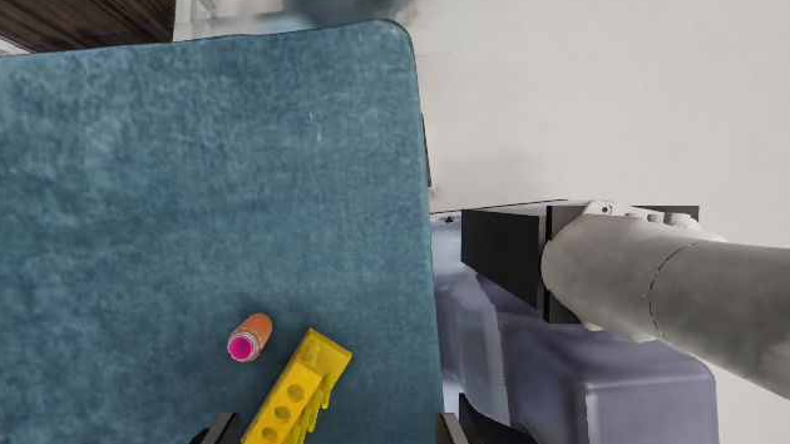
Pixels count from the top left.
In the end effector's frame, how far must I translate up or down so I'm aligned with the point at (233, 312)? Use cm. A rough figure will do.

7 cm down

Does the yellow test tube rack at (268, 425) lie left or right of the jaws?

left

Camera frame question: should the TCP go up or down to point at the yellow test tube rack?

down

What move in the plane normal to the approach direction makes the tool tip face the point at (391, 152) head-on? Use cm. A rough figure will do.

6 cm to the right and 17 cm up

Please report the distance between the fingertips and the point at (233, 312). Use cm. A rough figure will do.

approx. 36 cm

